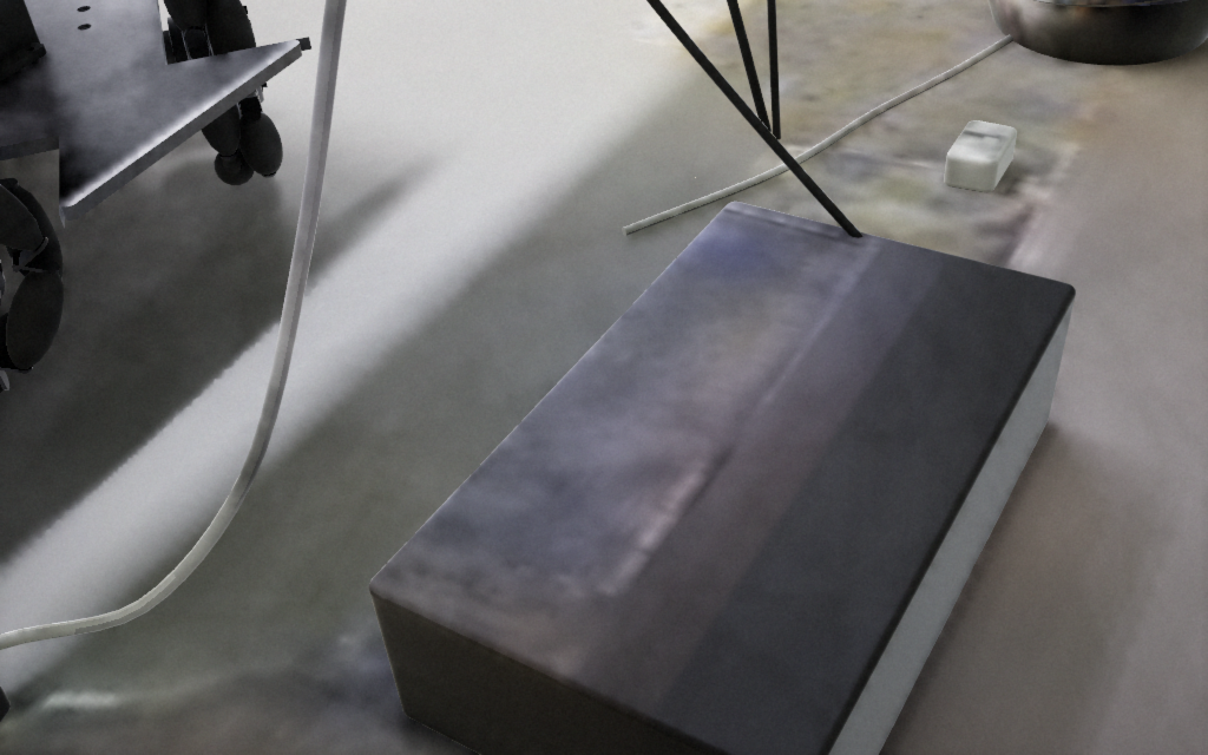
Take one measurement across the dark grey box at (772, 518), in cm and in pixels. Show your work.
Physical size ≈ 20.7 cm
Endpoints: (541, 401), (951, 609)
Apparent size = √((951 - 541)² + (609 - 401)²) = 460 px
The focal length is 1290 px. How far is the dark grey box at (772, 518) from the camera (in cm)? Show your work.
Depth = focal length × physical size / apparent size = 1290 × 20.7 / 460 = 58.0 cm
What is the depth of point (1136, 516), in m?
0.650
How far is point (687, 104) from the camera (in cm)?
99.4
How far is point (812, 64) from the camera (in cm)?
103.0
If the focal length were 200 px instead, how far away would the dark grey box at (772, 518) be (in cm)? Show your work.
Depth = focal length × physical size / apparent size = 200 × 20.7 / 460 = 9.0 cm
